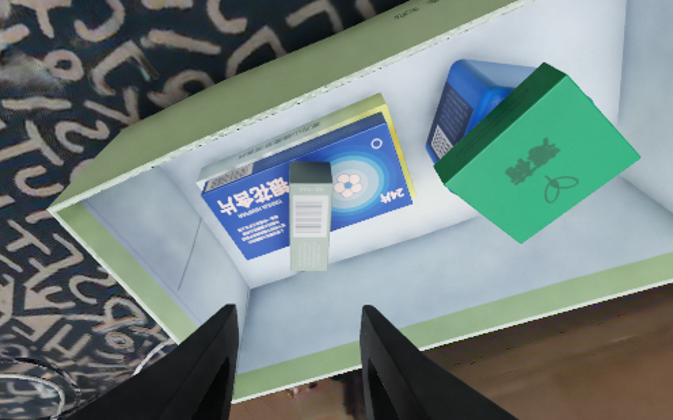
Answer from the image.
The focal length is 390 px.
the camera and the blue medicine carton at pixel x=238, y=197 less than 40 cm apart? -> Yes
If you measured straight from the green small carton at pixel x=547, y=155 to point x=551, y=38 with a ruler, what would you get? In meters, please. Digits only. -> 0.084
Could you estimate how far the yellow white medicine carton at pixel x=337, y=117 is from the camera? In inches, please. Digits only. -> 8.7
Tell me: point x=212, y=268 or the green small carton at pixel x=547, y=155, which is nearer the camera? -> green small carton at pixel x=547, y=155
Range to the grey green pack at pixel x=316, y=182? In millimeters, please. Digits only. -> 191
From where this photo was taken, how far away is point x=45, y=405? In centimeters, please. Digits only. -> 39.0
